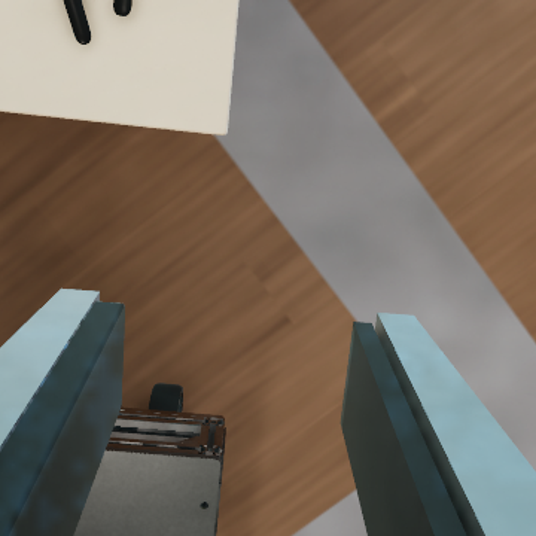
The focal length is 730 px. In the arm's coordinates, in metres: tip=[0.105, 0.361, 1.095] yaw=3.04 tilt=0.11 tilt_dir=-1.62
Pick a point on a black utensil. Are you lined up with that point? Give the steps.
Black utensil: at (78, 18)
Going straight down, the gripper lands at: (248, 151)
Gap right in the image ≈ -0.106 m
Gap up in the image ≈ 0.084 m
Image right, in the arm's axes = (cos(yaw), sin(yaw)) = (cos(3.04), sin(3.04)) = (-0.995, 0.101)
Image up, in the arm's axes = (-sin(yaw), cos(yaw)) = (-0.101, -0.995)
Move = gap right × image right + gap up × image up = -0.106 × (-0.995, 0.101) + 0.084 × (-0.101, -0.995) = (0.097, -0.094) m
Target = tip + move = (0.105, 0.361) + (0.097, -0.094) = (0.202, 0.267) m
Length of the move = √(0.097² + (-0.094)²) = 0.135 m
Lined up (within 0.02 m)? 0.135 ≥ 0.02, so no
